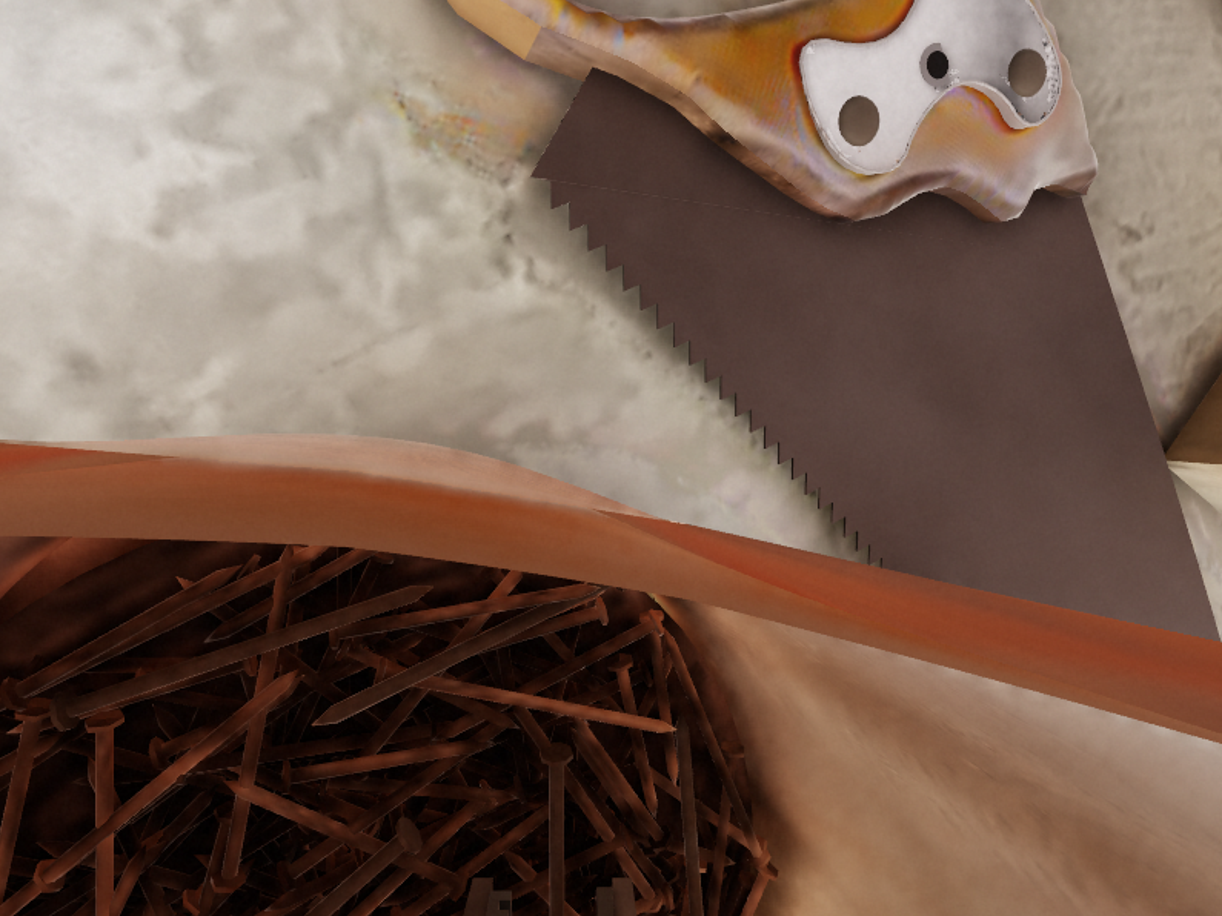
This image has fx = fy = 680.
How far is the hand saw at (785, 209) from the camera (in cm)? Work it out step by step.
Physical span: about 12.2 cm
Opposite edges: (639, 304), (1055, 35)
Span in pixels = sqrt((1055 - 639)^2 + (304 - 35)^2) = 495 px
Depth = focal length * physical span / span in pixels = 680 * 12.2 / 495 = 16.8 cm
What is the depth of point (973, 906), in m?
0.114
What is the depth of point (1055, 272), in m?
0.197
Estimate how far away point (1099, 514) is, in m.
0.217
